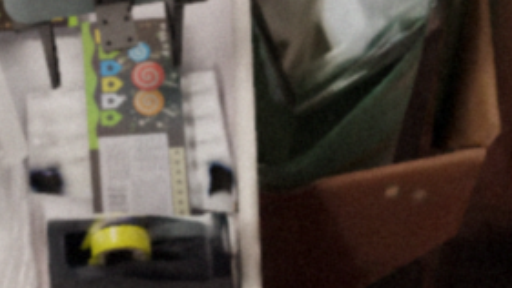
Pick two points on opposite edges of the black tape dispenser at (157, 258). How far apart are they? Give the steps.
Physical span ≈ 14.8 cm
Opposite edges: (47, 266), (234, 254)
Span in the image = √((234 − 47)² + (266 − 254)²) = 187 px
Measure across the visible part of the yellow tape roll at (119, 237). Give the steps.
Physical span ≈ 4.7 cm
Opposite edges: (91, 241), (151, 243)
Span in the image = √((151 − 91)² + (243 − 241)²) = 60 px
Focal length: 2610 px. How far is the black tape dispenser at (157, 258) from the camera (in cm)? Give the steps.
Distance = focal length × physical span ÷ span in the image = 2610 × 14.8 ÷ 187 = 206.6 cm
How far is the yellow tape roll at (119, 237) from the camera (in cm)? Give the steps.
Distance = focal length × physical span ÷ span in the image = 2610 × 4.7 ÷ 60 = 204.4 cm
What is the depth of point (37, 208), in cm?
215.1
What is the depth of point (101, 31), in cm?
193.9
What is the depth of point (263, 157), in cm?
242.0
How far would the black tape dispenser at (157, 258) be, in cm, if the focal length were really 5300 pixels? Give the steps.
Distance = focal length × physical span ÷ span in the image = 5300 × 14.8 ÷ 187 = 419.5 cm
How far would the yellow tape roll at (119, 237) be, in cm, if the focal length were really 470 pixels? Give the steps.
Distance = focal length × physical span ÷ span in the image = 470 × 4.7 ÷ 60 = 36.8 cm
